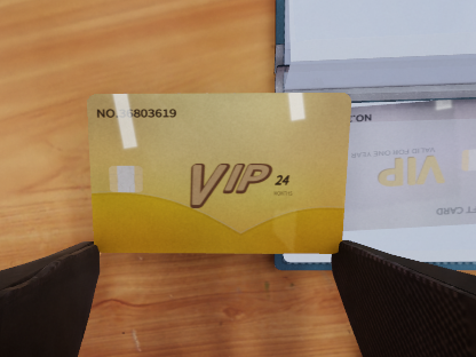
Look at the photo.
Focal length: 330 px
Check whether the silver card at 445,110 sits less than 20 centimetres away from the jaw tips. True or false?
=> True
